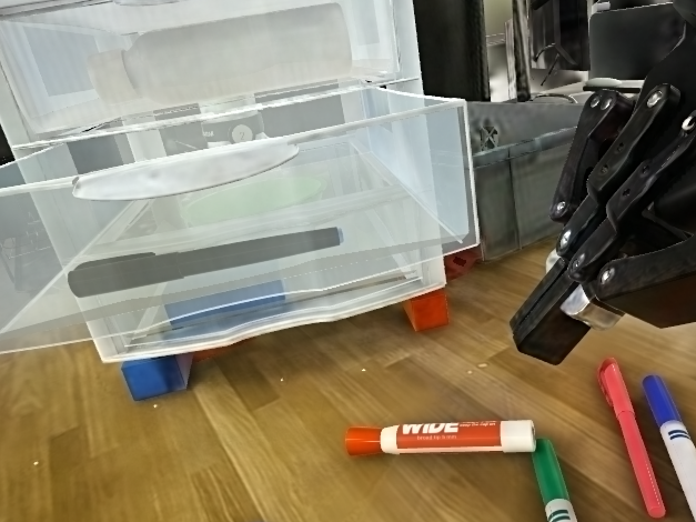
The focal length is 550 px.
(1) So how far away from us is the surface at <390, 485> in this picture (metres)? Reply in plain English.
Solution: 0.325 m.
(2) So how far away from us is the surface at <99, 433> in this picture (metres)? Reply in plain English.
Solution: 0.439 m.
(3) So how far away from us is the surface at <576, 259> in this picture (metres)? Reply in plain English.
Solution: 0.194 m.
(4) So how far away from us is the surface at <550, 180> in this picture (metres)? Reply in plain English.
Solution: 0.609 m.
